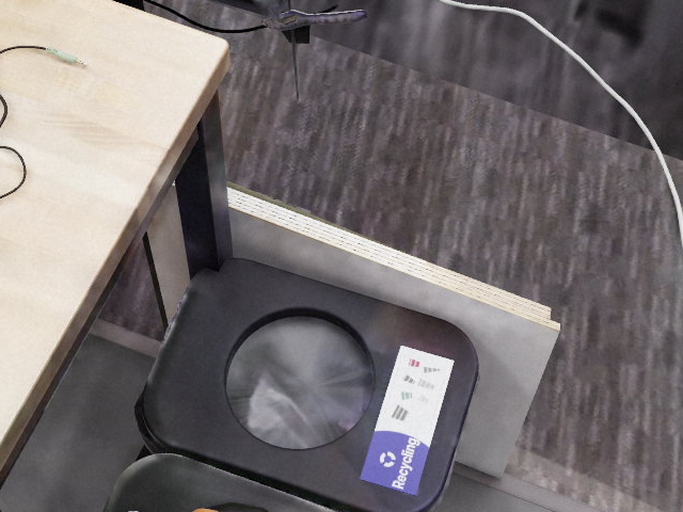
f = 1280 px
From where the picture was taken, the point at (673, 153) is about 8.3 feet away.
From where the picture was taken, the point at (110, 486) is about 7.1 feet away.
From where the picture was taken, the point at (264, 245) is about 5.9 feet away.
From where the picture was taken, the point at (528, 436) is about 7.3 feet away.
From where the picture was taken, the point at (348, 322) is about 5.8 feet away.
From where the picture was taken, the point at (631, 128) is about 8.4 feet away.
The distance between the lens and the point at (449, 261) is 7.9 feet.
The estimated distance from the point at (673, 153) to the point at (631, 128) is 0.3 feet.
